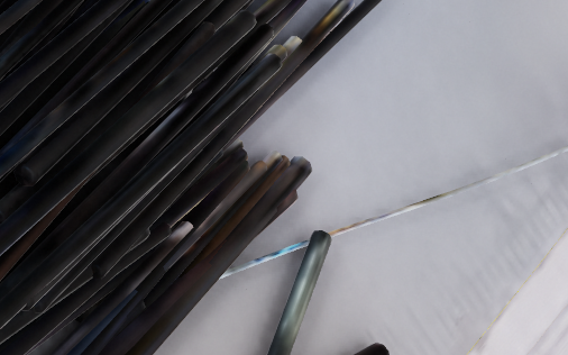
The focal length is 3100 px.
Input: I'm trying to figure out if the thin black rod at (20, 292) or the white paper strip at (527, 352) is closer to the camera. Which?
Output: The thin black rod.
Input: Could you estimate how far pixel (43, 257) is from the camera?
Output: ~510 millimeters.
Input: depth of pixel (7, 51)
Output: ~514 millimeters.
